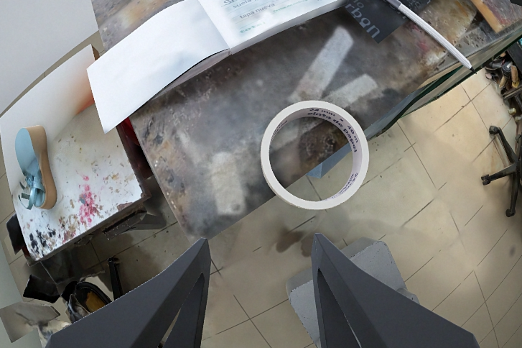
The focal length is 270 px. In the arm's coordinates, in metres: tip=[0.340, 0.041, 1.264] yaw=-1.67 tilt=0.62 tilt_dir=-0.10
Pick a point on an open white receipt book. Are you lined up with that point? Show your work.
Open white receipt book: at (212, 14)
Spot straight below the gripper: (265, 206)
Offset right in the picture ≈ -0.057 m
Offset up in the picture ≈ 0.221 m
Picture right, in the arm's axes = (cos(yaw), sin(yaw)) = (cos(-1.67), sin(-1.67)) = (-0.099, -0.995)
Picture up, in the arm's axes = (-sin(yaw), cos(yaw)) = (0.995, -0.099)
Move = offset right · picture right + offset up · picture up = -0.057 · (-0.099, -0.995) + 0.221 · (0.995, -0.099) = (0.226, 0.035) m
New position = tip + move = (0.340, 0.041) + (0.226, 0.035) = (0.566, 0.076) m
Length of the move = √(0.226² + 0.035²) = 0.229 m
Lined up (within 0.02 m)? 0.229 ≥ 0.02, so no
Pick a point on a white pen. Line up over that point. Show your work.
White pen: at (412, 15)
Spot straight below the gripper: (265, 206)
Offset right in the picture ≈ 0.191 m
Offset up in the picture ≈ 0.241 m
Picture right, in the arm's axes = (cos(yaw), sin(yaw)) = (cos(-1.67), sin(-1.67)) = (-0.099, -0.995)
Picture up, in the arm's axes = (-sin(yaw), cos(yaw)) = (0.995, -0.099)
Move = offset right · picture right + offset up · picture up = 0.191 · (-0.099, -0.995) + 0.241 · (0.995, -0.099) = (0.221, -0.214) m
New position = tip + move = (0.340, 0.041) + (0.221, -0.214) = (0.561, -0.173) m
Length of the move = √(0.221² + (-0.214)²) = 0.308 m
Already lined up (within 0.02 m)? 0.308 ≥ 0.02, so no
